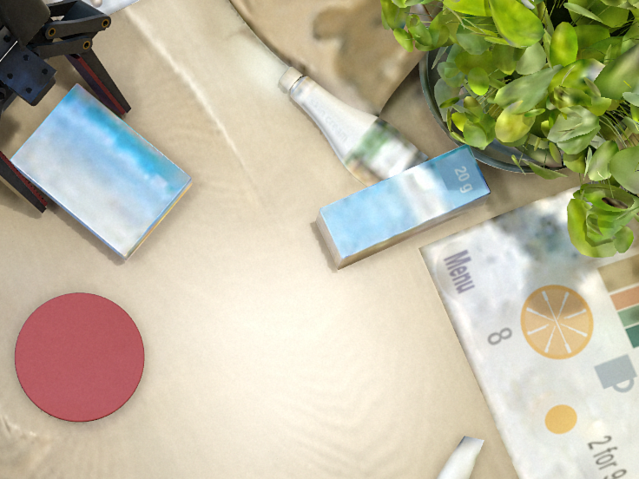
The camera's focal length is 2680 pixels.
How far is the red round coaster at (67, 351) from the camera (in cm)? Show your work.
True span ≈ 8.9 cm
Opposite edges: (50, 415), (108, 299)
Span in pixels = √((108 − 50)² + (415 − 299)²) = 130 px
Distance from the camera = focal length × true span ÷ span in pixels = 2680 × 8.9 ÷ 130 = 183.5 cm
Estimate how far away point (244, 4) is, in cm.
186.8
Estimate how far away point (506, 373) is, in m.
1.84
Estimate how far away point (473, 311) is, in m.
1.85
